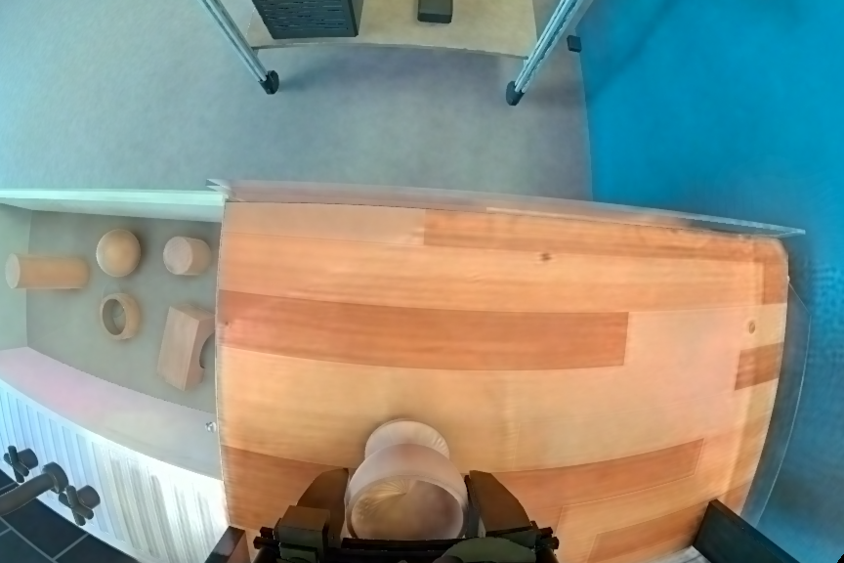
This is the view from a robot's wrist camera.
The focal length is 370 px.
<question>How far does the short wooden cylinder at pixel (185, 248) lie from the point of view of this shot in cm? Roughly is fine.</question>
<answer>24cm.</answer>
<question>What distance along the pointing axis separates the jaws from the ring at pixel (132, 305) in cm? Roughly is fine.</question>
<answer>12cm.</answer>
<question>Is the tall wooden cylinder at pixel (60, 276) left or right of the robot hand?</question>
<answer>Left.</answer>
<question>What planar nudge makes the fingers point straight at the wooden ball at pixel (112, 248) in cm? Roughly is fine.</question>
<answer>Left 24cm, up 11cm.</answer>
<question>wrist view, fingers at the wooden arch block at pixel (176, 353), up or down?</question>
<answer>Up.</answer>
<question>Move the end effector until it points at the ring at pixel (132, 305) — how far in each direction, sideways and vertical in cm? Roughly is fine.</question>
<answer>Left 24cm, up 6cm.</answer>
<question>Find the depth of the wooden arch block at pixel (176, 353). [cm] Roughly is fine.</question>
<answer>23cm.</answer>
<question>In the tool frame, what's the up-or-down component of the offset to the tall wooden cylinder at pixel (60, 276) from the tool axis in cm? Roughly is fine.</question>
<answer>Up 8cm.</answer>
